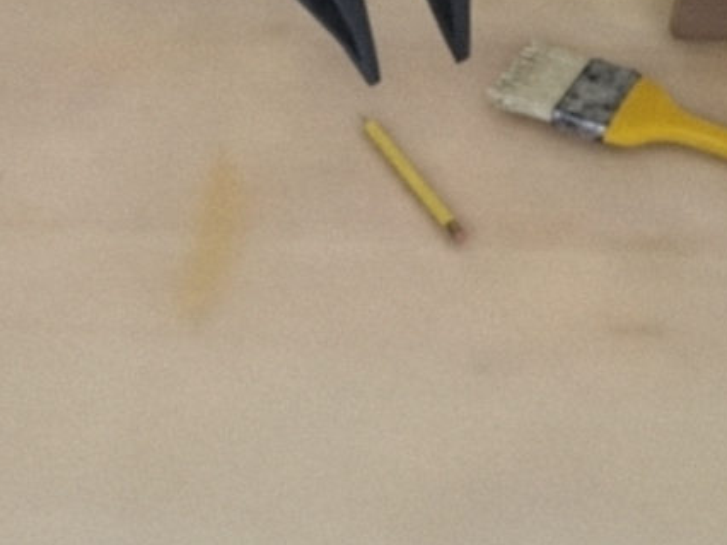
Between point (364, 518) and point (267, 135), which is at greater depth?
point (267, 135)

Let me know the depth of the paint brush located at (574, 93).
658 millimeters

Find the distance between point (439, 128) and the camera.
660 millimeters

Tell me how far it is between point (364, 518) and point (721, 267).
253 millimeters

Would you say point (721, 267) lies more than 200 millimeters from where the camera is?
yes

Identify the one closer to the camera: point (528, 238) or point (663, 477).
point (663, 477)

How far would I have to move to get from point (663, 477) to the paint brush located at (574, 93) in a straight line?
274 millimeters

